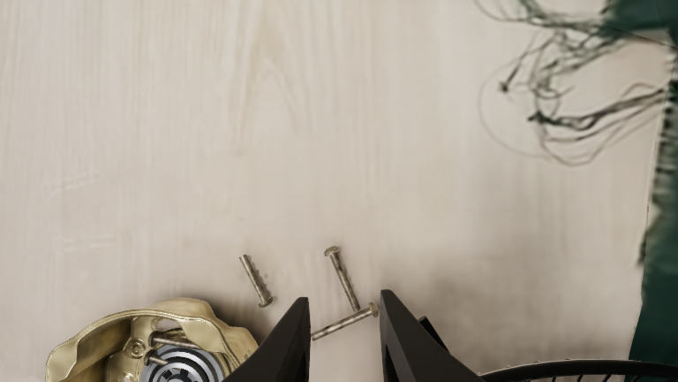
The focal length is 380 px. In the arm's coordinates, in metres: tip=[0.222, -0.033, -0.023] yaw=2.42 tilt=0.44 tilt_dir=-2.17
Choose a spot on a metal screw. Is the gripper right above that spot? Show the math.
Metal screw: at (332, 250)
Spot straight below the gripper: (352, 262)
Error right in the image ~ -0.009 m
Error up in the image ~ 0.008 m
Image right, in the arm's axes = (cos(yaw), sin(yaw)) = (cos(2.42), sin(2.42)) = (-0.751, 0.661)
Image up, in the arm's axes = (-sin(yaw), cos(yaw)) = (-0.661, -0.751)
Move = error right * image right + error up * image up = -0.009 * (-0.751, 0.661) + 0.008 * (-0.661, -0.751) = (0.001, -0.012) m
Target = tip + move = (0.222, -0.033) + (0.001, -0.012) = (0.223, -0.045) m
Distance to move = sqrt(0.001**2 + (-0.012)**2) = 0.012 m
Lined up (within 0.02 m)? 0.012 < 0.02, so yes
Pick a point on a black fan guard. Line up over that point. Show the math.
Black fan guard: at (558, 366)
Spot straight below the gripper: (352, 262)
Error right in the image ~ 0.076 m
Error up in the image ~ -0.030 m
Image right, in the arm's axes = (cos(yaw), sin(yaw)) = (cos(2.42), sin(2.42)) = (-0.751, 0.661)
Image up, in the arm's axes = (-sin(yaw), cos(yaw)) = (-0.661, -0.751)
Move = error right * image right + error up * image up = 0.076 * (-0.751, 0.661) + (-0.030) * (-0.661, -0.751) = (-0.037, 0.073) m
Target = tip + move = (0.222, -0.033) + (-0.037, 0.073) = (0.185, 0.040) m
Distance to move = sqrt((-0.037)**2 + 0.073**2) = 0.082 m
Lined up before moving (within 0.02 m)? 0.082 >= 0.02, so no
